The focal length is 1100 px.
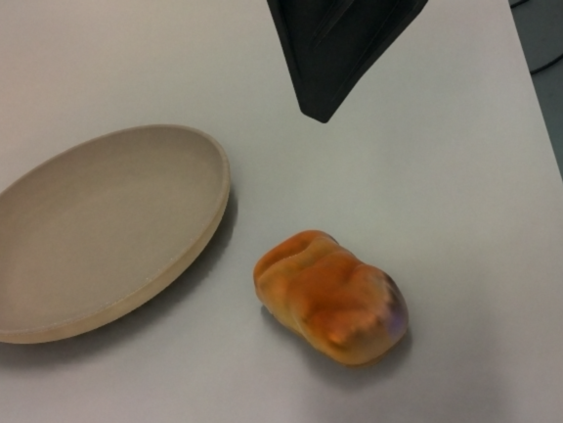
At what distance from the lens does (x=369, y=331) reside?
1.948 feet

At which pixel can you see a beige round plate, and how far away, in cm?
(21, 283), 79.7 cm

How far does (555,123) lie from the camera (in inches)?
83.42

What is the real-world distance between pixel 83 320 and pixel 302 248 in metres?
0.151

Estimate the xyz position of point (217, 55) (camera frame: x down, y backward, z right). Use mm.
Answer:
(-138, -979, -57)

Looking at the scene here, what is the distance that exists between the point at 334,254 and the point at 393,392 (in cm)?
9.0

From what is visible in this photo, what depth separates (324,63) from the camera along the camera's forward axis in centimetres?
44.3

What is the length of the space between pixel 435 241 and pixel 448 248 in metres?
0.012

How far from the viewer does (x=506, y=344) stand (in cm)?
59.0

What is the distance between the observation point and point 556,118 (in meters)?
2.130

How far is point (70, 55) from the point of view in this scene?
109.5cm

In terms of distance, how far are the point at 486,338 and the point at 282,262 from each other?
12.6 cm

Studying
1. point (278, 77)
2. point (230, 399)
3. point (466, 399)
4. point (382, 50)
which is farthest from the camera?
point (278, 77)

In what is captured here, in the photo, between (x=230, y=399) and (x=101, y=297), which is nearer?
(x=230, y=399)

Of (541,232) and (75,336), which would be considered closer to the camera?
(541,232)

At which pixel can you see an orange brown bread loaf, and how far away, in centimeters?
(365, 331), 59.4 centimeters

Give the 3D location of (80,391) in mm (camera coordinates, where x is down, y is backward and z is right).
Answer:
(112, -688, -125)

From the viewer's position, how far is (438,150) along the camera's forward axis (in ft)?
2.456

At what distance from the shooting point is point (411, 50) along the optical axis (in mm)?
864
